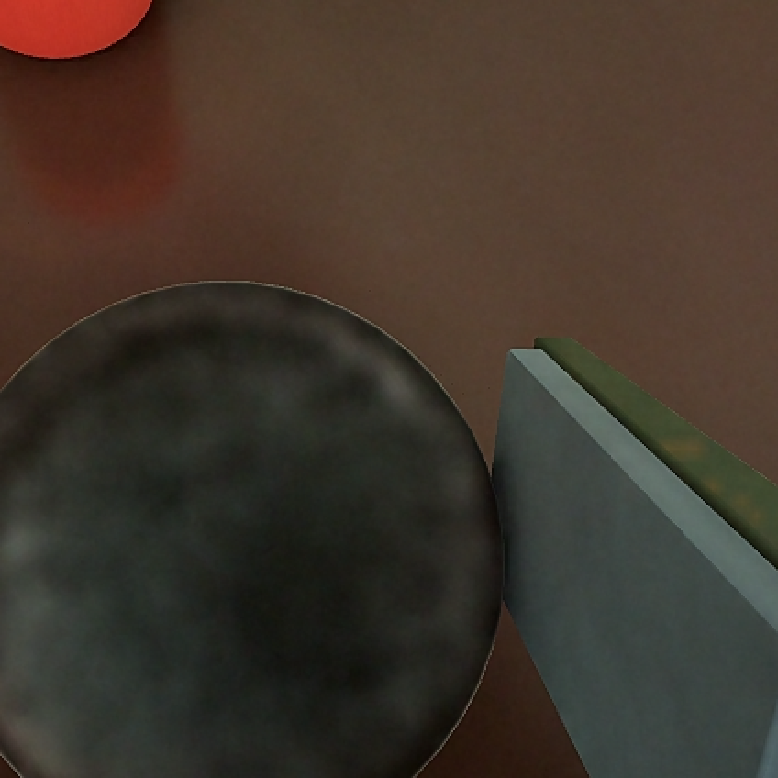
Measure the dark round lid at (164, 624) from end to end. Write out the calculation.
Actual size ~ 5.1 cm
Opposite edges: (16, 773), (423, 366)
Size in pixels = sqrt((423 - 16)**2 + (773 - 366)**2) = 576 px
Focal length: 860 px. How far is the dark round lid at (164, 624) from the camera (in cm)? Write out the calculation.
Depth = focal length * actual size / size in pixels = 860 * 5.1 / 576 = 7.6 cm
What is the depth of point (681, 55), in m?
0.20
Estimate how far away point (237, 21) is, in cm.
19.8
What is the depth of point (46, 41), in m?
0.18
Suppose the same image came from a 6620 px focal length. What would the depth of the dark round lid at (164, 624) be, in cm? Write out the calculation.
Depth = focal length * actual size / size in pixels = 6620 * 5.1 / 576 = 58.6 cm
